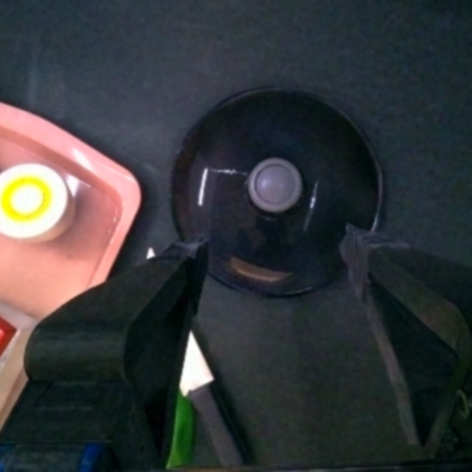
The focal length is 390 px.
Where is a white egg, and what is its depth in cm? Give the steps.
Pixel: (45, 201)
Edges: (29, 164), (29, 242)
Size in the image = 242 - 164 = 78 px
Real size ≈ 4.1 cm
Distance = focal length · real size / size in the image = 390 · 4.1 / 78 = 20.5 cm
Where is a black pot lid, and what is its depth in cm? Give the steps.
Pixel: (286, 143)
Edges: (212, 279), (336, 104)
Size in the image = √((336 - 212)² + (279 - 104)²) = 214 px
Real size ≈ 11.7 cm
Distance = focal length · real size / size in the image = 390 · 11.7 / 214 = 21.3 cm
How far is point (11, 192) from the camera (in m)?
0.193
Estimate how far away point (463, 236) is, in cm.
21.4
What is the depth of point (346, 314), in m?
0.214
